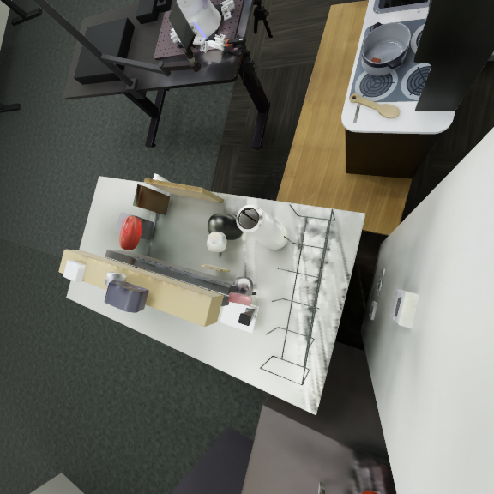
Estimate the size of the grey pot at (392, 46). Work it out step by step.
Physical size ≈ 12.8 cm
Edges: (362, 49), (407, 49)
Apparent size = 407 − 362 = 45 px
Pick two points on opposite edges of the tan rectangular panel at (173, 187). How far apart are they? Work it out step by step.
Physical size ≈ 21.5 cm
Edges: (144, 182), (219, 196)
Apparent size = √((219 − 144)² + (196 − 182)²) = 76 px
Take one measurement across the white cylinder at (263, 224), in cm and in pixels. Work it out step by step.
Physical size ≈ 5.5 cm
Edges: (254, 238), (270, 215)
Apparent size = √((270 − 254)² + (238 − 215)²) = 28 px
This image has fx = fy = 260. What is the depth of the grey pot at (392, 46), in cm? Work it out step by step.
Depth = focal length × physical size / apparent size = 260 × 12.8 / 45 = 74.0 cm
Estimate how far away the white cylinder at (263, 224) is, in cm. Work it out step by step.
Depth = focal length × physical size / apparent size = 260 × 5.5 / 28 = 51.1 cm
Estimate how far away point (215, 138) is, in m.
2.079
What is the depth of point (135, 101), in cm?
193.3
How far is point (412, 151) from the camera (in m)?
0.971
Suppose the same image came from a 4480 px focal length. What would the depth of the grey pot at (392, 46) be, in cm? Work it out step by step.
Depth = focal length × physical size / apparent size = 4480 × 12.8 / 45 = 1274.3 cm
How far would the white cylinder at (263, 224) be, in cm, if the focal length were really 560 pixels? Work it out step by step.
Depth = focal length × physical size / apparent size = 560 × 5.5 / 28 = 110.0 cm
